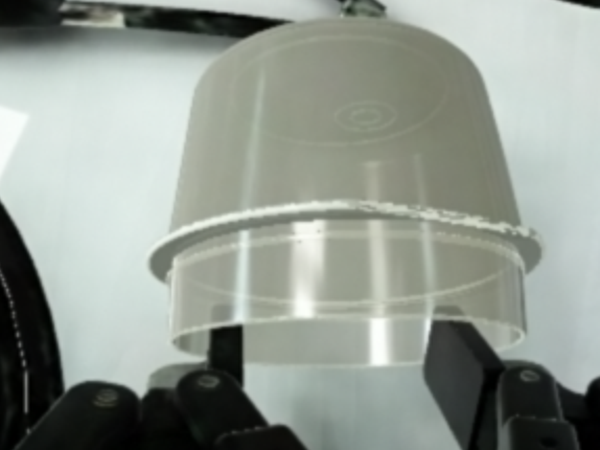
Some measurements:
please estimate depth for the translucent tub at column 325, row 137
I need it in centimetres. 12.5
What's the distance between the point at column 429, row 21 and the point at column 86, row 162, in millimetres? 141
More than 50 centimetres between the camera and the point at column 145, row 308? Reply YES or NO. NO
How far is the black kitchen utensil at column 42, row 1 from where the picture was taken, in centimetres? 20.5
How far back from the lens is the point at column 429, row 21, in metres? 0.249
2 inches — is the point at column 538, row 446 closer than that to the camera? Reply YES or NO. NO
